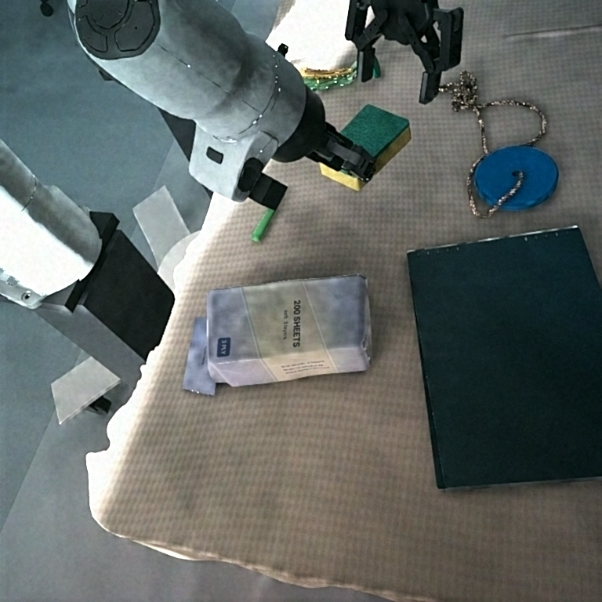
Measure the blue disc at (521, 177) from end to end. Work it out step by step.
Real size ≈ 10.5 cm
Edge pixels: (474, 177), (558, 177)
Size in pixels = 558 − 474 = 84 px
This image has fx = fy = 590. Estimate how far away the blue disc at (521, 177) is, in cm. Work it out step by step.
Distance from the camera = focal length × real size ÷ size in pixels = 590 × 10.5 ÷ 84 = 73.8 cm
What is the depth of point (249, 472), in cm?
67.6
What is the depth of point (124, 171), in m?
2.044
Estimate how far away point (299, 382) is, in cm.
71.8
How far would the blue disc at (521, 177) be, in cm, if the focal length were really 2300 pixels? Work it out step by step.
Distance from the camera = focal length × real size ÷ size in pixels = 2300 × 10.5 ÷ 84 = 287.5 cm
